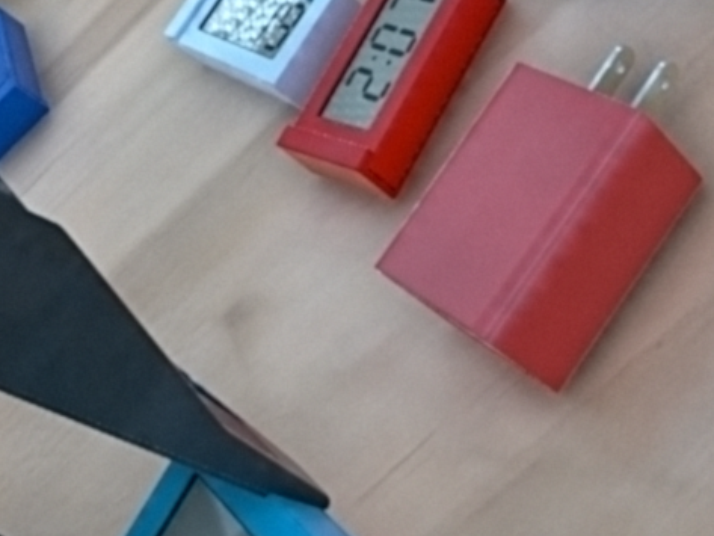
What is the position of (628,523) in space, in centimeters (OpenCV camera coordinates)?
(5.1, 4.7, 23.9)

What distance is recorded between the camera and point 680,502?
0.23m

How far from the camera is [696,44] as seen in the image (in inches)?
10.97

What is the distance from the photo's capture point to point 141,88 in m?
0.41

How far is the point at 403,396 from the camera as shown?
0.29 m

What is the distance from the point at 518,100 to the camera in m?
0.26

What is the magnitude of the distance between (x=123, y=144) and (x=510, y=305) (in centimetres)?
20.0

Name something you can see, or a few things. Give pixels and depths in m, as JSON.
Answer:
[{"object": "dark blue block", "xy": [3, 62], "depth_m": 0.445}]

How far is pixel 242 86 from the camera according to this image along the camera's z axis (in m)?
0.38

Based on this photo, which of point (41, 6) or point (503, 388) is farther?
point (41, 6)

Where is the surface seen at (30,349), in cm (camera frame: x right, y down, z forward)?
(-4.1, 1.0, 16.1)

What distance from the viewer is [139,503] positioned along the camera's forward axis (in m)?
0.33

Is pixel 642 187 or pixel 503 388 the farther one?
pixel 503 388

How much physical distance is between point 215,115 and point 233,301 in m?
0.07

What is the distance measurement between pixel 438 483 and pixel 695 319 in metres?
0.06

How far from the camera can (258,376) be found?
319 millimetres

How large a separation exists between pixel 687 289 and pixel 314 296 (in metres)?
0.10
